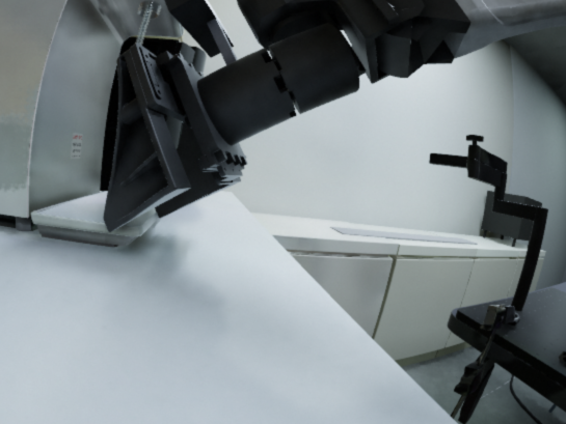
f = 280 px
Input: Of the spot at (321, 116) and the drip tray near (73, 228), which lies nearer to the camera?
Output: The drip tray near (73, 228)
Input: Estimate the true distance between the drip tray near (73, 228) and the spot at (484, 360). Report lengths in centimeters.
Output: 51.0 cm
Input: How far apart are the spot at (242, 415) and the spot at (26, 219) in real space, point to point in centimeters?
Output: 24.4 cm
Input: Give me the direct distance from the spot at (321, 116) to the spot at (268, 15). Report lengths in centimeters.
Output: 128.4 cm
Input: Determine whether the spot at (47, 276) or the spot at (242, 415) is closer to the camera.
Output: The spot at (242, 415)
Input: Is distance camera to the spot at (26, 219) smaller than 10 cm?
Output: Nope
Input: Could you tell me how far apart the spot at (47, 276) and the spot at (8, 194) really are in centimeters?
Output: 11.7 cm
